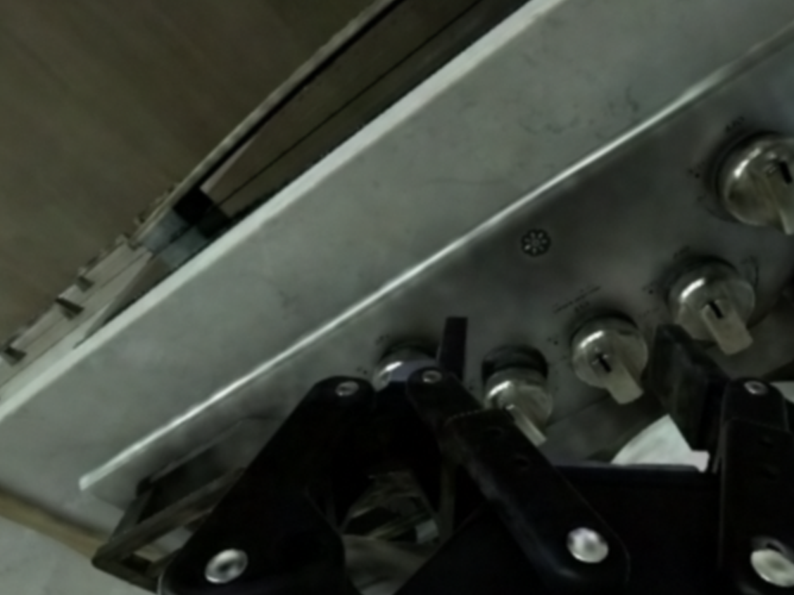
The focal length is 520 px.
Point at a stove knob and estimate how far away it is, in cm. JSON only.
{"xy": [708, 307], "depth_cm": 25.8}
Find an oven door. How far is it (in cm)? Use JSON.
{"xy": [175, 218], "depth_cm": 51.8}
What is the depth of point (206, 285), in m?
0.296
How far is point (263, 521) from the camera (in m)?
0.078
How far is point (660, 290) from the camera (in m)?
0.298
